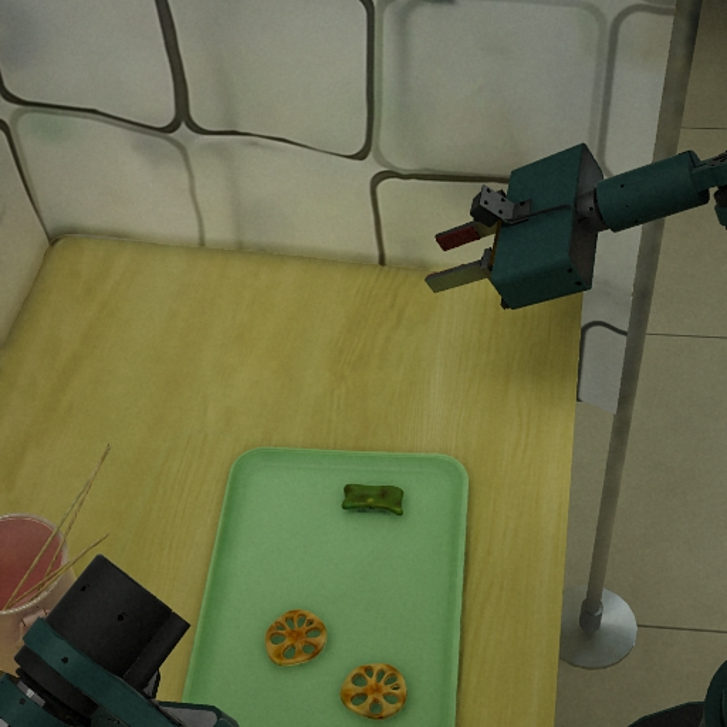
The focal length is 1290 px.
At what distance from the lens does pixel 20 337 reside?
1.353 metres

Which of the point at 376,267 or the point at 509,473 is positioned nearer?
the point at 509,473

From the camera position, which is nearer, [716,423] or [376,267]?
[376,267]

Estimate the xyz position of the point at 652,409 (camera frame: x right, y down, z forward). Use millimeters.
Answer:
(493, 79, 2199)

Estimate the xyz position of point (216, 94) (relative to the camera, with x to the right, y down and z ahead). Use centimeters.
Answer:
(-14.2, -26.0, 124.6)

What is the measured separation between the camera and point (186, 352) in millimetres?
1327

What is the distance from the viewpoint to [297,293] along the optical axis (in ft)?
4.518

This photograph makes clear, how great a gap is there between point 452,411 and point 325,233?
10.03 inches

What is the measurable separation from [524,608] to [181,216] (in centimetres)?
57.6

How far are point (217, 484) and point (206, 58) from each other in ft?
1.312

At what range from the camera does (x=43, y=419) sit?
1276mm

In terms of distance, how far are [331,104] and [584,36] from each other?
0.250m

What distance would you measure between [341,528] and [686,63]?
0.525 metres

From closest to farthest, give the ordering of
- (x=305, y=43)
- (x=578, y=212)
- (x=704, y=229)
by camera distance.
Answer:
(x=578, y=212) < (x=305, y=43) < (x=704, y=229)

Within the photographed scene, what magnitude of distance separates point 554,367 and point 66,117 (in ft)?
1.829

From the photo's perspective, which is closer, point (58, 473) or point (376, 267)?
point (58, 473)

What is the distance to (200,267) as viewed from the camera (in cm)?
141.1

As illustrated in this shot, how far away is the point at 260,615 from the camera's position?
111.2 centimetres

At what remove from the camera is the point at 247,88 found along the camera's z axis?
4.053ft

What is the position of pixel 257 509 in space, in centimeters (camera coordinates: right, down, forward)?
(-9.7, 13.4, 118.8)

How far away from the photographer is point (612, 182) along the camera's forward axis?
108.6 cm

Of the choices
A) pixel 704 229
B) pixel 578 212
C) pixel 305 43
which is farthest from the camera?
pixel 704 229

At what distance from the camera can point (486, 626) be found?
1.098m
